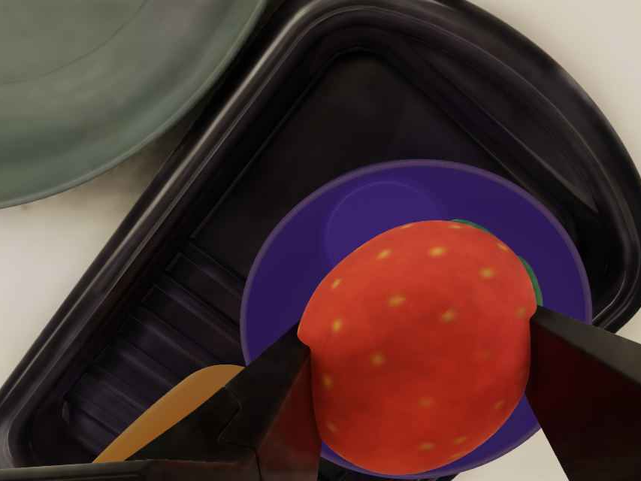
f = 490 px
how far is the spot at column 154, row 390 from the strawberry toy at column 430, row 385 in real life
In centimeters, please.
I get 16.2 cm.

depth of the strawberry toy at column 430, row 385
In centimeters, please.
Looks like 8.1 cm.

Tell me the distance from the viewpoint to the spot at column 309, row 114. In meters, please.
0.177 m, roughly.

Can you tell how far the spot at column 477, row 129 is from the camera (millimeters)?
The depth is 174 mm.

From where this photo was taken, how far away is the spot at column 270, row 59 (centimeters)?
Roughly 14.7 cm from the viewpoint.

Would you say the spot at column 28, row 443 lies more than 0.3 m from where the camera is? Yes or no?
no

